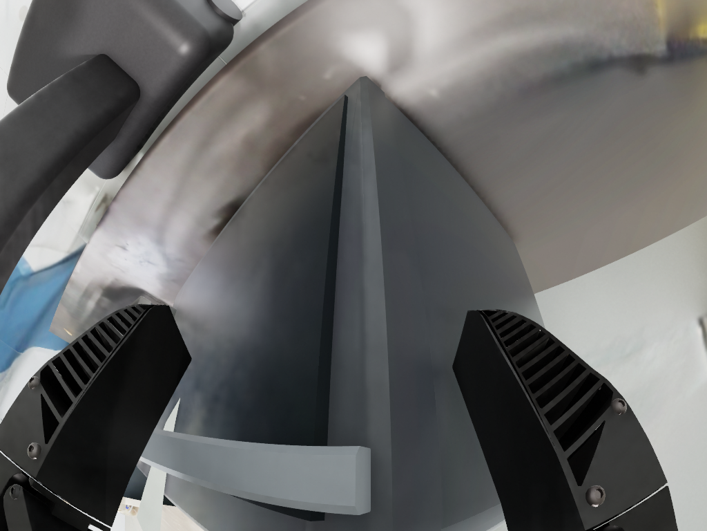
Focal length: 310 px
[request] Tell me how far into the scene point (97, 353) sits, measured from the camera. In cm, please. A rough figure will do. Spell it out.
[reply] six centimetres
[request] What's the depth of point (161, 14) in this frame? In cm, please. A rough figure will do. Spell it out.
[reply] thirty-one centimetres
[request] What's the range from the camera to point (72, 72)? In cm, please. A rough figure will do. Spell it out.
[reply] twenty-seven centimetres
[request] Tell me how far it is between point (97, 353) and point (161, 14). In cm, please. A rough figure will do. Spell it out.
[reply] fifty-five centimetres
[request] depth of point (342, 341)
In cm, please. A rough figure will do. Spell it out.
[reply] eight centimetres
[request] For this image, determine the depth of point (509, 274). In cm, please. A rough figure will do. Spell it out.
[reply] twenty-three centimetres
